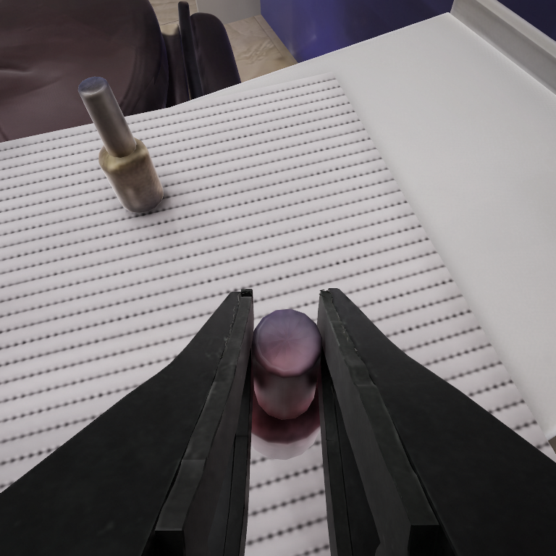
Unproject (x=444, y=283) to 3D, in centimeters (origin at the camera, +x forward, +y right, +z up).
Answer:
(22.4, 8.9, -0.3)

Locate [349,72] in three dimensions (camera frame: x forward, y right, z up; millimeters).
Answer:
(320, 54, 157)

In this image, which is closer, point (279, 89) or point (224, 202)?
point (224, 202)

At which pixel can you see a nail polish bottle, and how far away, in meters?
(129, 172), 0.223 meters

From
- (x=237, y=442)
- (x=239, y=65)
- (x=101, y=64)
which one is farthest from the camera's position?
(x=239, y=65)

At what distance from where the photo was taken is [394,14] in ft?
3.081

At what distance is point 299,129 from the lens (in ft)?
0.934

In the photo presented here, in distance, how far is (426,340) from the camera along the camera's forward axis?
0.681 feet

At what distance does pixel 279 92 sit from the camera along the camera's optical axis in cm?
30.4

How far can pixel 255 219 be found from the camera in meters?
0.248

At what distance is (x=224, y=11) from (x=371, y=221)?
5.598 ft

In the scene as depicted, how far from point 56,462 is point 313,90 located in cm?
30.7

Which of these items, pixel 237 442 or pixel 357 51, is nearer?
pixel 237 442

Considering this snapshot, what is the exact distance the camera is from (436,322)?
213mm

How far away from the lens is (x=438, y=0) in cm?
80.7

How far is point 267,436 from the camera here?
0.355 ft

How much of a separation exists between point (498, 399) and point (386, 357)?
160 millimetres

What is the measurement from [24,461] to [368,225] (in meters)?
0.208
